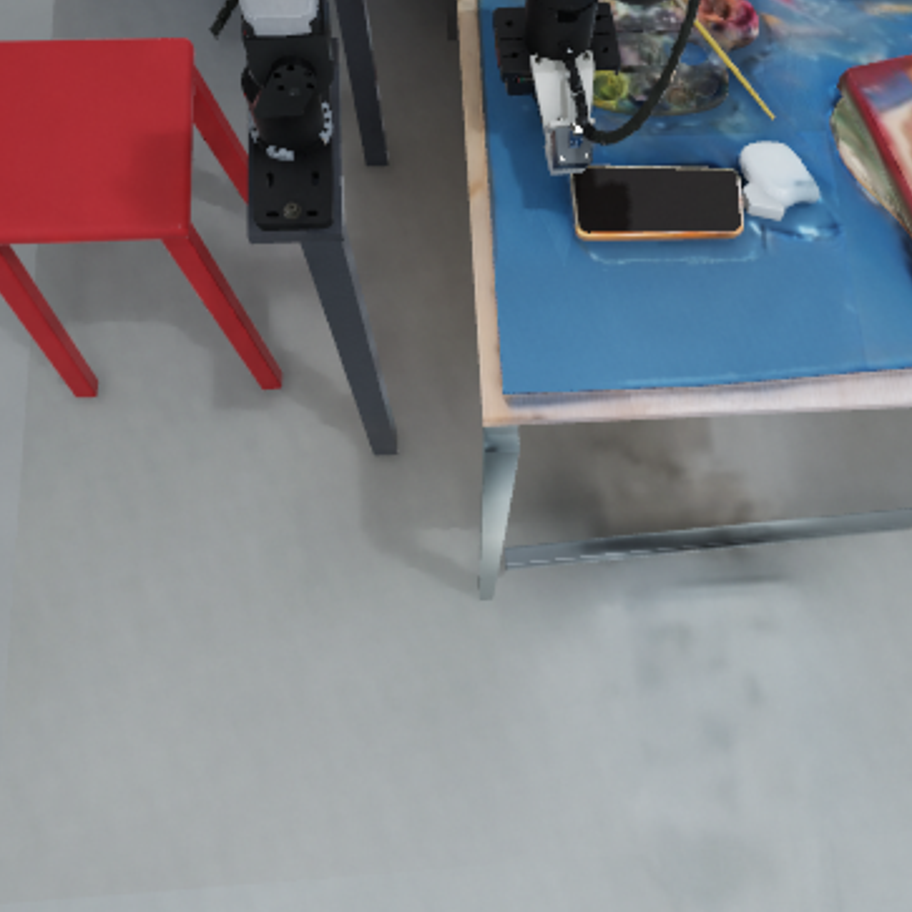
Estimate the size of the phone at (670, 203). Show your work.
Actual size ~ 15.3 cm
Endpoints: (573, 203), (740, 203)
Size in the image = 740 - 573 = 167 px
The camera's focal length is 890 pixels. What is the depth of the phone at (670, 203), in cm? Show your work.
Depth = focal length * actual size / size in the image = 890 * 15.3 / 167 = 81.5 cm
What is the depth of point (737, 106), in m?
0.852
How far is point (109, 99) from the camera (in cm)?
125.3
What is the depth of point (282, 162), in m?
0.801
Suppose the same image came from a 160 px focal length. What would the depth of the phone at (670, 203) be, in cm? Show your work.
Depth = focal length * actual size / size in the image = 160 * 15.3 / 167 = 14.7 cm
